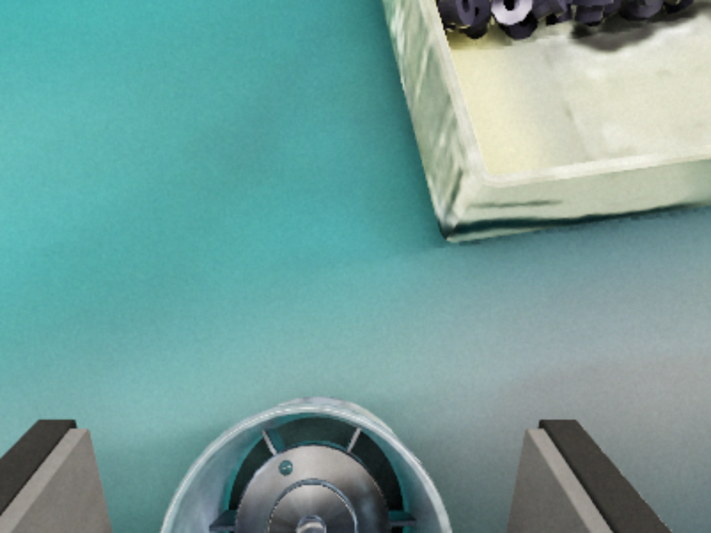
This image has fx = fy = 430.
Q1. Is distance camera to the point at (396,385) smaller than 10 centimeters?
Options: Yes | No
A1. No

Q2. How far apart are the point at (153,383) and the point at (142,262) in real space, point to point?
Options: 2.9 centimeters | 4.2 centimeters
A2. 4.2 centimeters

Q3. At what distance from the camera does the point at (676,530) appear?
Options: 27.9 centimeters | 12.8 centimeters | 18.9 centimeters | 41.2 centimeters
A3. 12.8 centimeters

Q4. Find the depth of the point at (695,330).
Options: 67.8 centimeters | 14.8 centimeters | 31.7 centimeters
A4. 14.8 centimeters

Q5. Work out how far the point at (695,330) is from the point at (396,385).
Options: 9.9 centimeters | 20.5 centimeters | 4.8 centimeters | 2.3 centimeters
A5. 9.9 centimeters

Q6. I'd like the distance from the camera to the point at (438,110).
Options: 43.4 centimeters | 78.2 centimeters | 13.4 centimeters | 24.1 centimeters
A6. 13.4 centimeters

